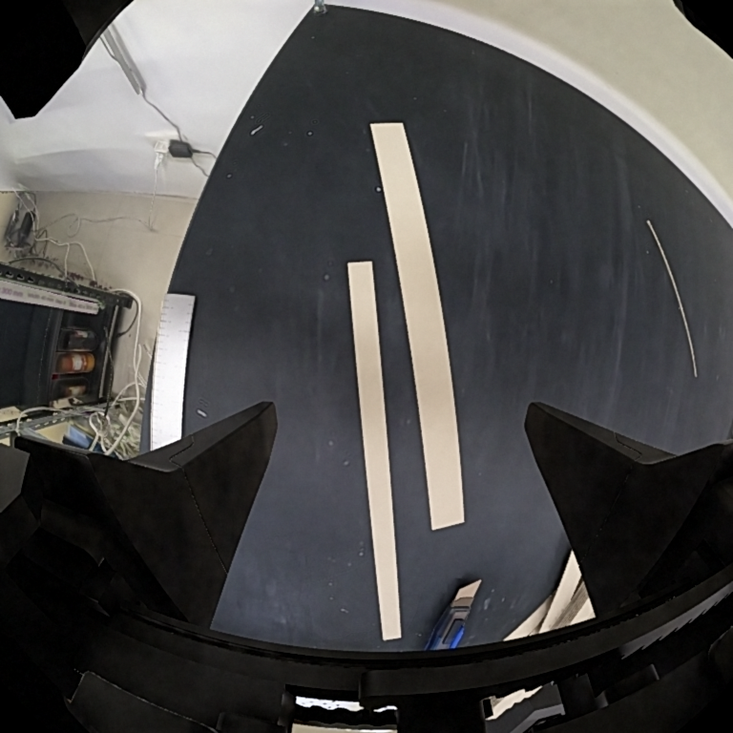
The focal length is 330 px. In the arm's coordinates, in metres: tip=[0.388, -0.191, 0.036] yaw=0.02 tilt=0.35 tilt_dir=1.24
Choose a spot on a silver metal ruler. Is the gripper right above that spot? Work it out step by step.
Silver metal ruler: at (166, 392)
Spot straight below the gripper: (369, 386)
Error right in the image ≈ -0.146 m
Error up in the image ≈ -0.005 m
Image right, in the arm's axes = (cos(yaw), sin(yaw)) = (cos(0.02), sin(0.02)) = (1.000, 0.020)
Image up, in the arm's axes = (-sin(yaw), cos(yaw)) = (-0.020, 1.000)
Move = error right × image right + error up × image up = -0.146 × (1.000, 0.020) + (-0.005) × (-0.020, 1.000) = (-0.146, -0.008) m
New position = tip + move = (0.388, -0.191) + (-0.146, -0.008) = (0.242, -0.199) m
Length of the move = √((-0.146)² + (-0.008)²) = 0.146 m
Lined up (within 0.02 m)? 0.146 ≥ 0.02, so no
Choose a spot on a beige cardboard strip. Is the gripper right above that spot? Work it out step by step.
Beige cardboard strip: at (438, 437)
Spot straight below the gripper: (369, 386)
Error right in the image ≈ 0.049 m
Error up in the image ≈ -0.037 m
Image right, in the arm's axes = (cos(yaw), sin(yaw)) = (cos(0.02), sin(0.02)) = (1.000, 0.020)
Image up, in the arm's axes = (-sin(yaw), cos(yaw)) = (-0.020, 1.000)
Move = error right × image right + error up × image up = 0.049 × (1.000, 0.020) + (-0.037) × (-0.020, 1.000) = (0.050, -0.036) m
New position = tip + move = (0.388, -0.191) + (0.050, -0.036) = (0.438, -0.227) m
Length of the move = √(0.050² + (-0.036)²) = 0.062 m
Lined up (within 0.02 m)? 0.062 ≥ 0.02, so no
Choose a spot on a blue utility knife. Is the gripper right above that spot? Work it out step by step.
Blue utility knife: at (461, 604)
Spot straight below the gripper: (369, 386)
Error right in the image ≈ 0.079 m
Error up in the image ≈ -0.192 m
Image right, in the arm's axes = (cos(yaw), sin(yaw)) = (cos(0.02), sin(0.02)) = (1.000, 0.020)
Image up, in the arm's axes = (-sin(yaw), cos(yaw)) = (-0.020, 1.000)
Move = error right × image right + error up × image up = 0.079 × (1.000, 0.020) + (-0.192) × (-0.020, 1.000) = (0.083, -0.190) m
New position = tip + move = (0.388, -0.191) + (0.083, -0.190) = (0.471, -0.381) m
Length of the move = √(0.083² + (-0.190)²) = 0.207 m
Lined up (within 0.02 m)? 0.207 ≥ 0.02, so no
